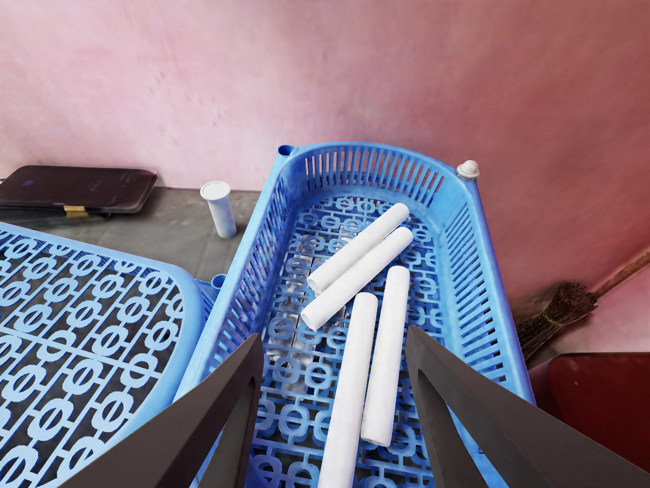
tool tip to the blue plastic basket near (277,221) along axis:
7in.
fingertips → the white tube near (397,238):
8in.
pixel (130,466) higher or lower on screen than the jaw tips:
Lower.
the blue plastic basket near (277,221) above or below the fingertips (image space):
Above.
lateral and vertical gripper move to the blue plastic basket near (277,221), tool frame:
Left: 2in / down: 1in.
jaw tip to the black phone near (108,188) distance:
15in.
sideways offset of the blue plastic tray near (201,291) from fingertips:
Left: 4in.
